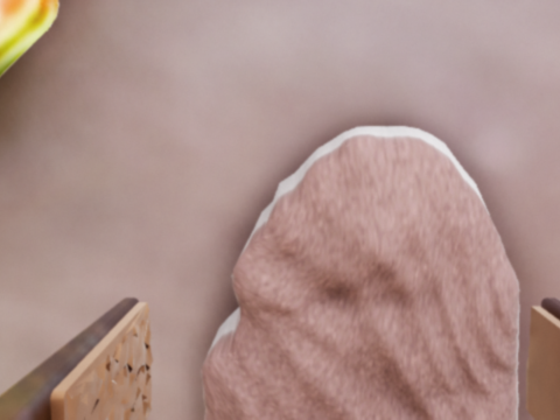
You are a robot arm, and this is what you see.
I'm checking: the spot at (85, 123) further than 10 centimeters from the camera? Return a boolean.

True

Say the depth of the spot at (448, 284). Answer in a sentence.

The spot at (448, 284) appears at a camera distance of 16.2 centimeters.

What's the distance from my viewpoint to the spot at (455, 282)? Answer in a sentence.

The image puts the spot at (455, 282) at a depth of 16.3 centimeters.

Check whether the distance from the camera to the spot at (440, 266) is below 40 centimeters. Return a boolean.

True

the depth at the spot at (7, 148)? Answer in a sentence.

The spot at (7, 148) lies at roughly 19.3 centimeters from the camera.

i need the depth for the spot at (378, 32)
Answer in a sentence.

Seen from the camera, the spot at (378, 32) lies at a depth of 17.9 centimeters.

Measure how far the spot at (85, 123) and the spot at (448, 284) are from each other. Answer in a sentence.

The straight-line distance between the spot at (85, 123) and the spot at (448, 284) is 12.1 centimeters.

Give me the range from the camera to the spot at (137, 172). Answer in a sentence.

The spot at (137, 172) has a depth from the camera of 19.2 centimeters.

